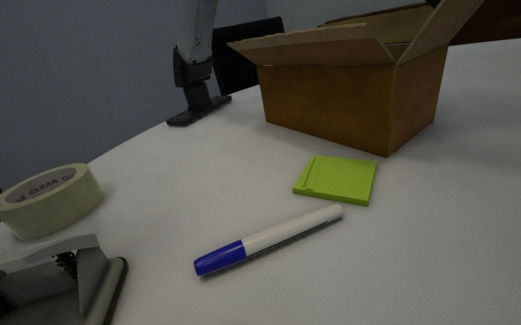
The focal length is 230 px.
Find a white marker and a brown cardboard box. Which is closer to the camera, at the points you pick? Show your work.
White marker: pixel (281, 235), depth ≈ 19.5 cm
Brown cardboard box: pixel (359, 95), depth ≈ 28.2 cm
Comparison: 19.5 < 28.2
Closer: white marker
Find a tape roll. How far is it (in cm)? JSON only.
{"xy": [28, 201], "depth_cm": 26.1}
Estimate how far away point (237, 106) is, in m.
0.62
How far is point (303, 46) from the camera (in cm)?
28.1
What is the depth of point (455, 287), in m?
0.15
